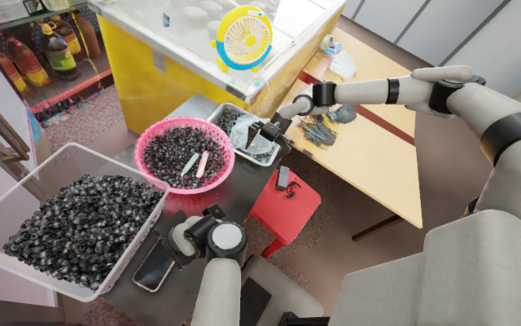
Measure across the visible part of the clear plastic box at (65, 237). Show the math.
True size ≈ 32.2 cm
Endpoints: (45, 286), (102, 154)
Size in the image = √((102 − 45)² + (286 − 154)²) = 144 px
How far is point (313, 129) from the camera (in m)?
1.467
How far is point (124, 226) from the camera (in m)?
0.571
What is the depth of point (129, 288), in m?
0.602
